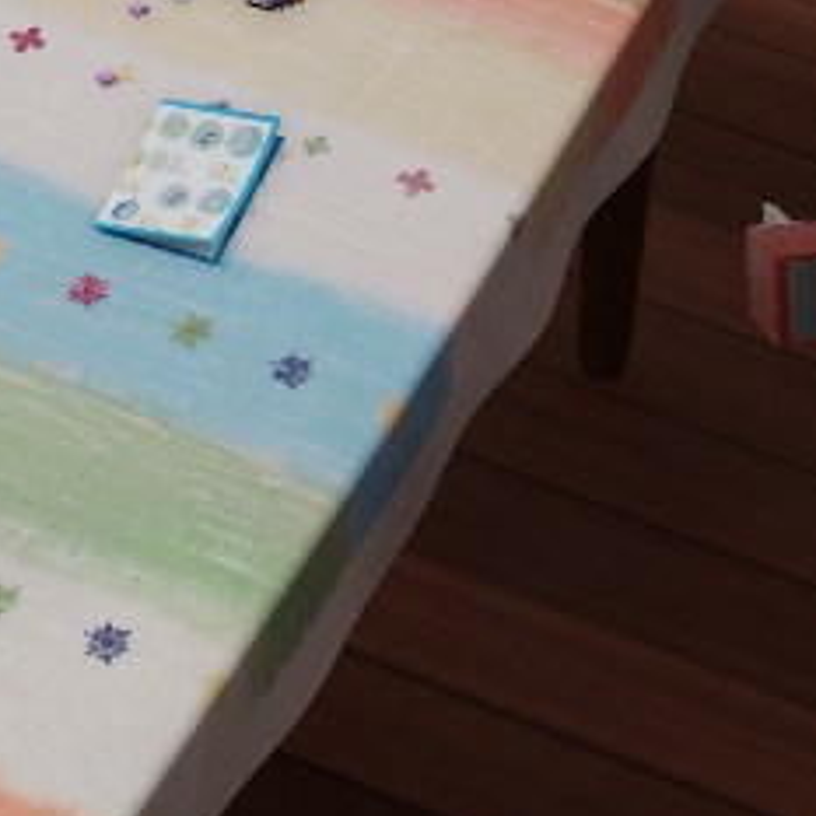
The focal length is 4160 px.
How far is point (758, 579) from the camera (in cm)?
298.1
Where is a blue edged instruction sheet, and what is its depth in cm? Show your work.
Location: (180, 215)
Edges: (140, 147), (248, 204)
Size in the image = √((248 - 140)² + (204 - 147)²) = 122 px
Real size ≈ 6.8 cm
Distance from the camera = focal length × real size / size in the image = 4160 × 6.8 / 122 = 231.9 cm
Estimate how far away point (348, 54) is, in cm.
226.8
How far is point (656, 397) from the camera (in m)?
3.098
